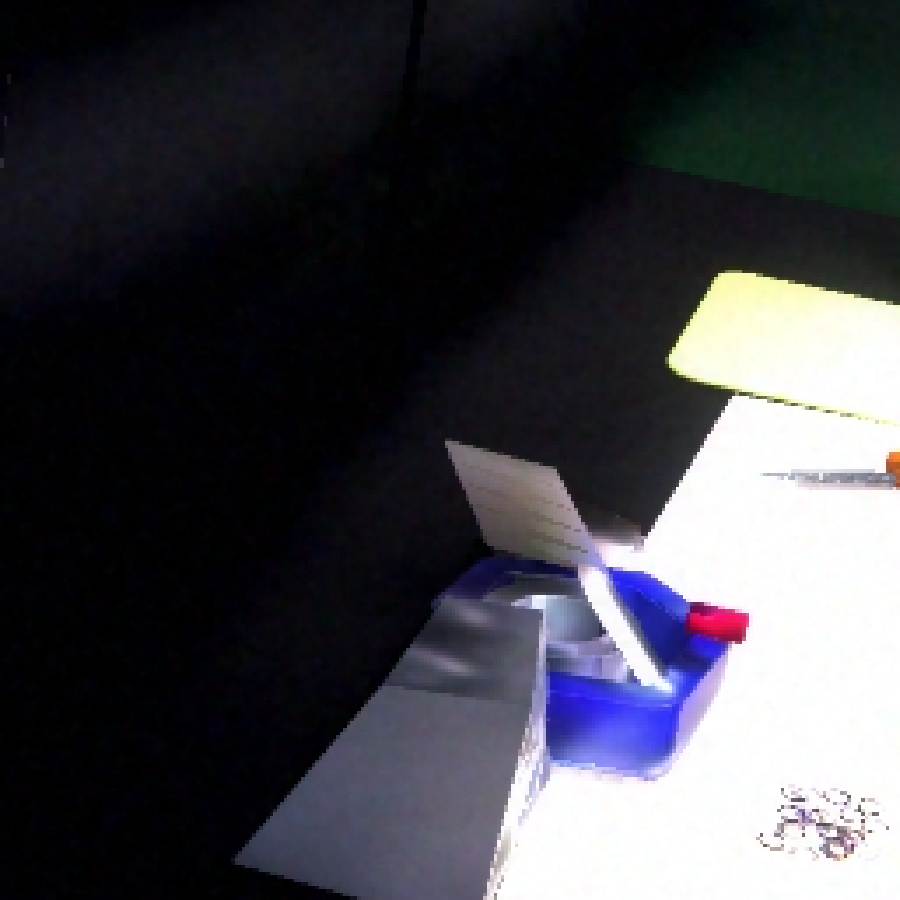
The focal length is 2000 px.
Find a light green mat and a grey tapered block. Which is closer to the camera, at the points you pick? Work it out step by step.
Light green mat: pixel (831, 327), depth ~ 146.5 cm
Grey tapered block: pixel (383, 835), depth ~ 70.5 cm
Depths: 70.5 < 146.5
Closer: grey tapered block
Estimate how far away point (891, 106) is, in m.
2.39
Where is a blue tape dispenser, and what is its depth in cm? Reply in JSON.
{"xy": [646, 705], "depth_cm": 80.9}
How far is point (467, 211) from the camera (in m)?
1.55
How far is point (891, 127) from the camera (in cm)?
226.6
